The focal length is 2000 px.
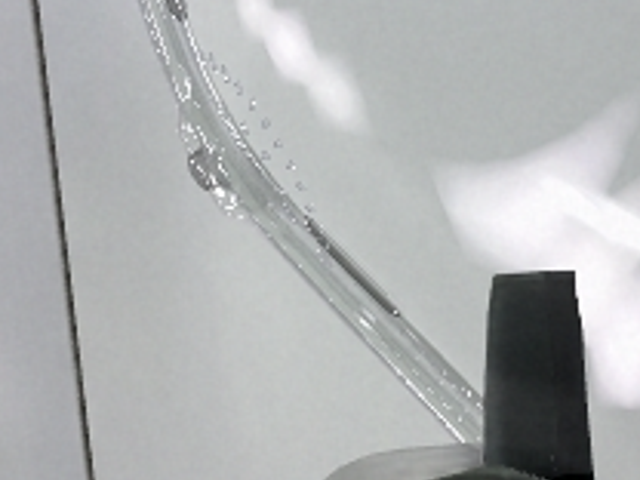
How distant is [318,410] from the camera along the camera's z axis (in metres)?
0.35

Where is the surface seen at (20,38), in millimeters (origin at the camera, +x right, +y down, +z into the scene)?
(-65, -44, 448)

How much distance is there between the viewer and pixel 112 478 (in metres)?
0.46

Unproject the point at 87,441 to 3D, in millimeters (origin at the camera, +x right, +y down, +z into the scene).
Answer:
(-54, 47, 472)

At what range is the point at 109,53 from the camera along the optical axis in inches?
15.85

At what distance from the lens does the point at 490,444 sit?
13.5 cm

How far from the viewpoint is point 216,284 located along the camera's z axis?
1.246 feet

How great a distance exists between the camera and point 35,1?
437 millimetres

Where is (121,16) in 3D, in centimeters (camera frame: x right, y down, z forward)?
(-3.8, -4.3, 39.3)

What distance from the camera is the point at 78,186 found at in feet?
1.43

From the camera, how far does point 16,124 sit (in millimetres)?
463

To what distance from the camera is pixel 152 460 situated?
1.419 feet
